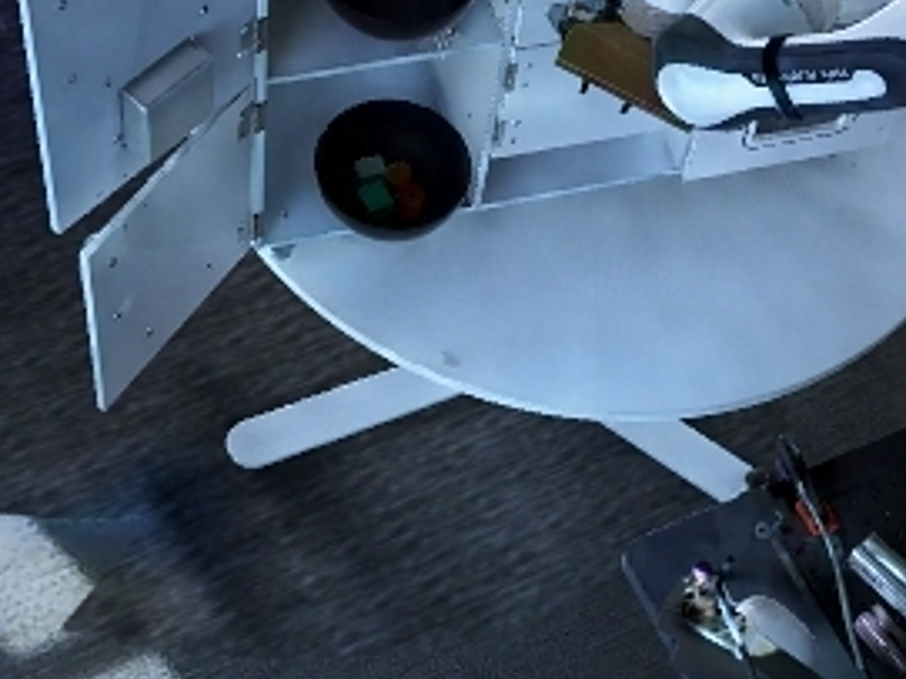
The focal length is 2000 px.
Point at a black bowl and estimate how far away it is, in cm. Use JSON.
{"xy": [426, 148], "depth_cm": 222.0}
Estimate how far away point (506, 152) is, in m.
2.12
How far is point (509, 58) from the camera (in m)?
1.98
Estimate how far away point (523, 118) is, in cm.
207.4
